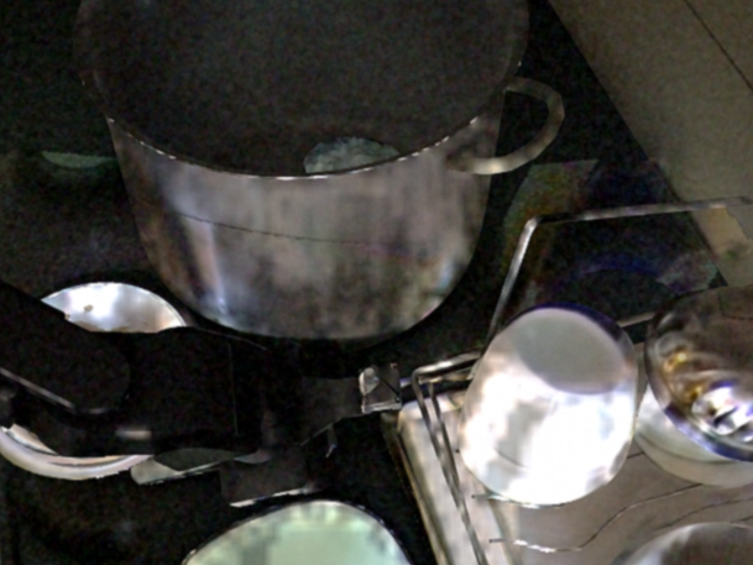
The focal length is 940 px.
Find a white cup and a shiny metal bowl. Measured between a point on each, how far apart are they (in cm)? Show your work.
White cup: at (559, 438), depth ≈ 60.6 cm
Shiny metal bowl: at (742, 350), depth ≈ 60.2 cm
Difference in the image plane ≈ 12.9 cm
Depth difference = 60.6 - 60.2 = 0.4 cm
Distance = √(difference in the image plane² + depth difference²) = √(12.9² + 0.4²) = 12.9 cm
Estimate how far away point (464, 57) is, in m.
0.787
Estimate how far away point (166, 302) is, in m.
0.731
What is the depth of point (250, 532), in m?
0.691
